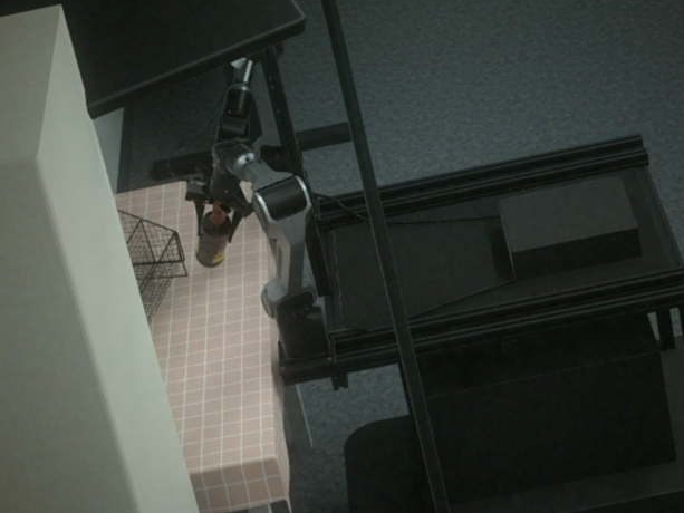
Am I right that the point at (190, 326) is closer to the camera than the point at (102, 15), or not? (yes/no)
no
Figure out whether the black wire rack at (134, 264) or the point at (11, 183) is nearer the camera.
point at (11, 183)
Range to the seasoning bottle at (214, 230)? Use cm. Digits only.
453
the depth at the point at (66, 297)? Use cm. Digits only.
314
